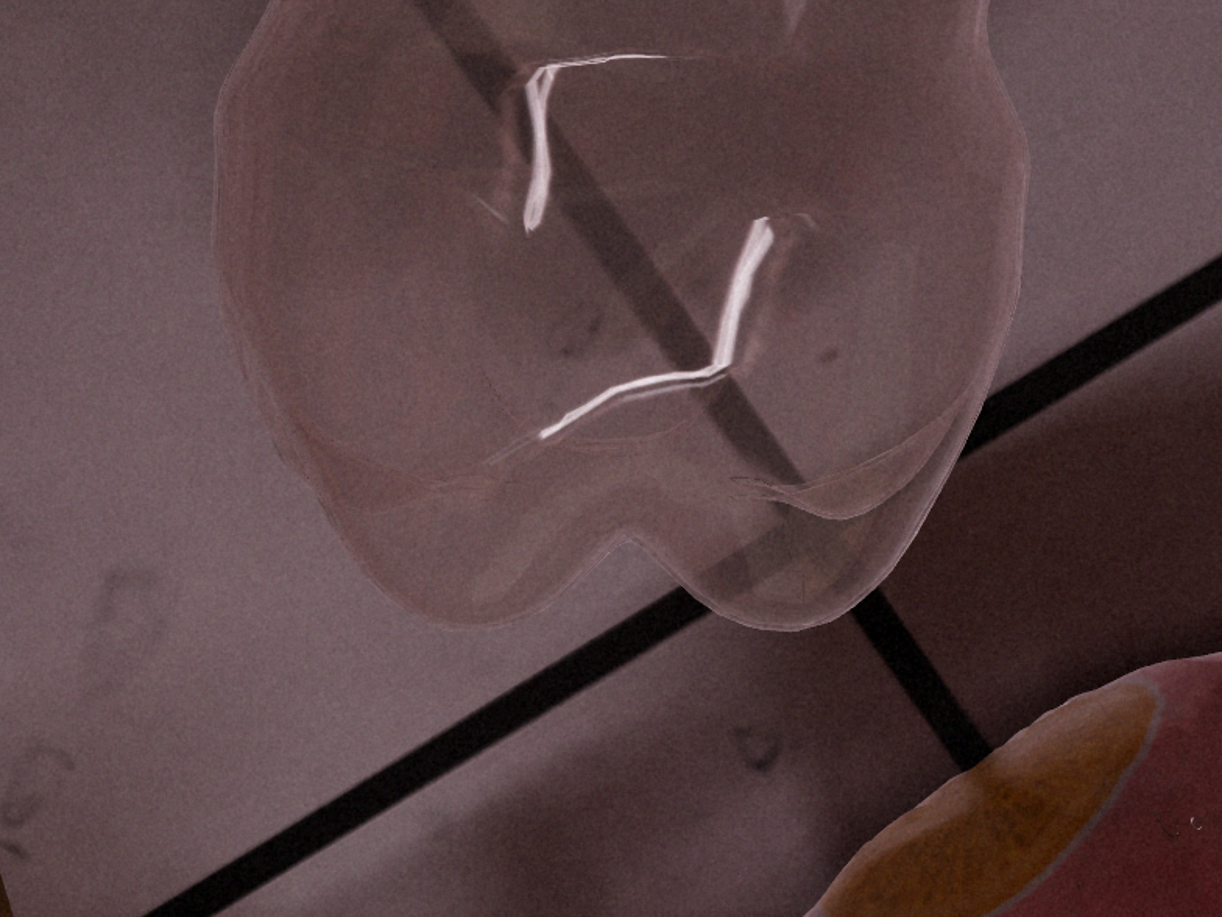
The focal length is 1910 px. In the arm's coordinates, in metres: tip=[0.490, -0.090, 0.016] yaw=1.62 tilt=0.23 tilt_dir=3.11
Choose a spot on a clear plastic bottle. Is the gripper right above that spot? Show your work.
Clear plastic bottle: pixel (565, 150)
Going straight down, the gripper lands at: (818, 550)
Gap right in the image ≈ -0.016 m
Gap up in the image ≈ 0.029 m
Image right, in the arm's axes = (cos(yaw), sin(yaw)) = (cos(1.62), sin(1.62)) = (-0.049, 0.999)
Image up, in the arm's axes = (-sin(yaw), cos(yaw)) = (-0.999, -0.049)
Move = gap right × image right + gap up × image up = -0.016 × (-0.049, 0.999) + 0.029 × (-0.999, -0.049) = (-0.028, -0.017) m
Target = tip + move = (0.490, -0.090) + (-0.028, -0.017) = (0.462, -0.107) m
Length of the move = √((-0.028)² + (-0.017)²) = 0.033 m
Lined up (within 0.02 m)? 0.033 ≥ 0.02, so no
